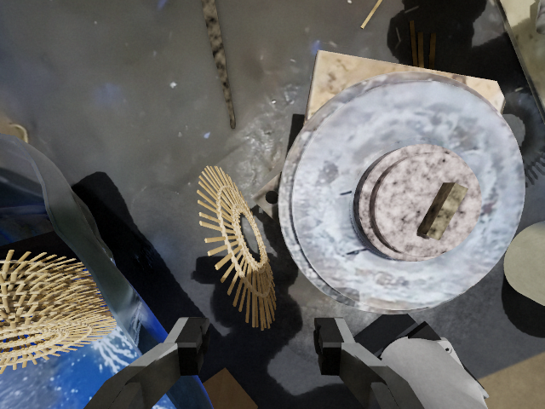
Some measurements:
Which of the round mottled grey disc at pixel (405, 182) and point (37, 370) is at the front, depth-wise? Answer: The round mottled grey disc at pixel (405, 182)
Is point (401, 290) at a shallower depth than point (436, 387)? Return a boolean. Answer: True
How far into the scene is point (479, 180), counting from the camera? No need to be exact. Answer: 17 centimetres
what depth is point (462, 148) at
No need to be exact. Answer: 17 centimetres
